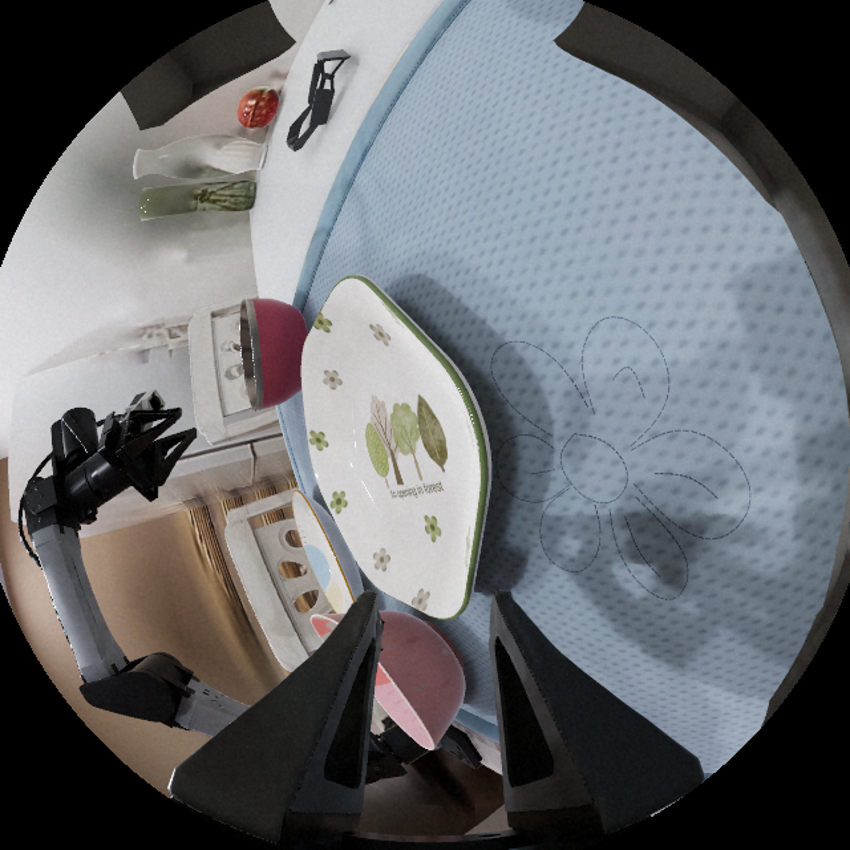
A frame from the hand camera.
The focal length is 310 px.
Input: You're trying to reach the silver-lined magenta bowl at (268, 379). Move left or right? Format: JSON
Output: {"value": "left"}
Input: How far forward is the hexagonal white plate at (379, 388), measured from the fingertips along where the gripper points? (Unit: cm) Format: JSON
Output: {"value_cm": 12.4}
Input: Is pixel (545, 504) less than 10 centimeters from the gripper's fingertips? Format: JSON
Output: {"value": true}
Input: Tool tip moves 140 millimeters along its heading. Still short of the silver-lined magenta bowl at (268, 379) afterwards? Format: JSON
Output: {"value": true}
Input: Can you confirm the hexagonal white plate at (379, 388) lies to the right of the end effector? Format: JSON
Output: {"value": false}
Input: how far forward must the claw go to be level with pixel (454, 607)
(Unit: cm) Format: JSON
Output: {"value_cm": 2.8}
